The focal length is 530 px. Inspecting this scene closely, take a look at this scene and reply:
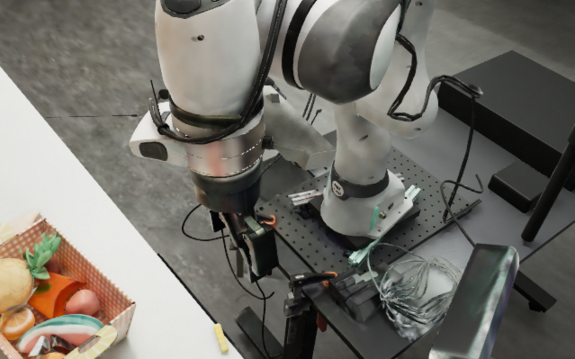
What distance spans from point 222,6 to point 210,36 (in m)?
0.024

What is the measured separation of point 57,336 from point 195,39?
0.627 metres

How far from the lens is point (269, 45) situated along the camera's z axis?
1.480ft

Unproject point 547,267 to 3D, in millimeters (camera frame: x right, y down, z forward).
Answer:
(1073, 364, 2196)

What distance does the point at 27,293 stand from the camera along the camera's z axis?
2.844ft

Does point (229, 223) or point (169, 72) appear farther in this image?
point (229, 223)

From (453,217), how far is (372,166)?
411 millimetres

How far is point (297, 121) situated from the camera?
0.570 m

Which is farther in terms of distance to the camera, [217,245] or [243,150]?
[217,245]

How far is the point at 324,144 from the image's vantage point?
54.7 centimetres

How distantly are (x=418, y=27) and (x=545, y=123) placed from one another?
30.82 inches

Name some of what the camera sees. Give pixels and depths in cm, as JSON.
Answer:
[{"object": "pineapple toy", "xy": [13, 274], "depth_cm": 85.5}, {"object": "yellow stick", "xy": [220, 338], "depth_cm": 89.7}]

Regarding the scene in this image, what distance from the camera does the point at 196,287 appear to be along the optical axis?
6.657 ft

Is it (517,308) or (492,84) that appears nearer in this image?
(492,84)

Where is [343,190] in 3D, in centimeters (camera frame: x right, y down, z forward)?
(11.7, 2.3, 111.7)

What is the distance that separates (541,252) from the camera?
7.402 ft

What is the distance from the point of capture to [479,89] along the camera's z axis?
905 millimetres

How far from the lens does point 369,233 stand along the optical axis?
117.2cm
